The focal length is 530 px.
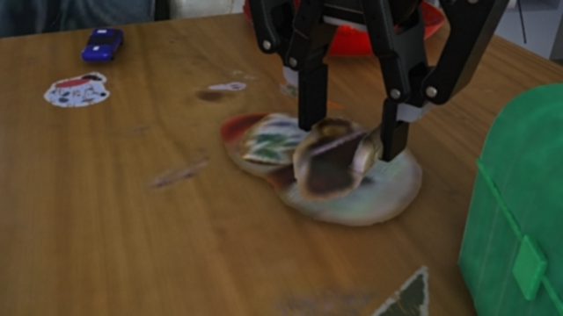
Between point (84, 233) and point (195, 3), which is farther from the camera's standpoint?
point (195, 3)

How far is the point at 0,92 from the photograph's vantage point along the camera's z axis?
0.425 m

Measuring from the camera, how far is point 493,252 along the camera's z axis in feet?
0.709

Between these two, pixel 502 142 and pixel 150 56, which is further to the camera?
pixel 150 56

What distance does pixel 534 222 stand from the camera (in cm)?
17.9

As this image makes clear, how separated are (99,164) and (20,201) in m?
0.052

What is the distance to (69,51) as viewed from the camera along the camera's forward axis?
0.502 meters

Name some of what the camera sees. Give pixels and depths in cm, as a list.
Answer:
- small dark cutout (326,158): 28.7 cm

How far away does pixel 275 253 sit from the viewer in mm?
269

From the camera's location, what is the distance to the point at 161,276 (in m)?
0.254

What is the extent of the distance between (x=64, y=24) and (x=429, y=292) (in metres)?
0.574

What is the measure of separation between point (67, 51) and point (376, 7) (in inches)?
14.29

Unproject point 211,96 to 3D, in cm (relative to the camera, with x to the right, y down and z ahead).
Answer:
(-5.6, -4.9, 42.1)

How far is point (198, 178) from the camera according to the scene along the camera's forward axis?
32.4 cm

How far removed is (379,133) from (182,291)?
129 mm

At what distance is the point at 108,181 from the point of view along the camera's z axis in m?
0.321

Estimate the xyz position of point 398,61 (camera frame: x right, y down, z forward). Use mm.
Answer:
(55, -46, 248)

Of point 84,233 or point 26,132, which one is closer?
point 84,233
